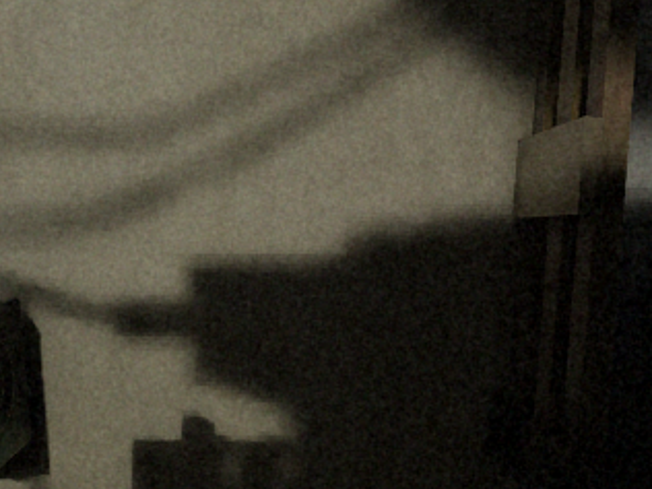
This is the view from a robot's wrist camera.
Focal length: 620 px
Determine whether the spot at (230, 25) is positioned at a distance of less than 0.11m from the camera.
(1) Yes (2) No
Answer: 2
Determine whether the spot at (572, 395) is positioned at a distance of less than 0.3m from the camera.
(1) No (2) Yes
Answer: 2
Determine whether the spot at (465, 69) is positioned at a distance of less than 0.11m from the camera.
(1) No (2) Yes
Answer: 1
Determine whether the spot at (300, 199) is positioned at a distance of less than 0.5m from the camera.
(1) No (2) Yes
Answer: 2
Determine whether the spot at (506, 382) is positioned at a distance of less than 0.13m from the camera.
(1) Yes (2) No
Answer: 2
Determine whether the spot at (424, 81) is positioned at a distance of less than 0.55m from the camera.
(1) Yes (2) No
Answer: 1
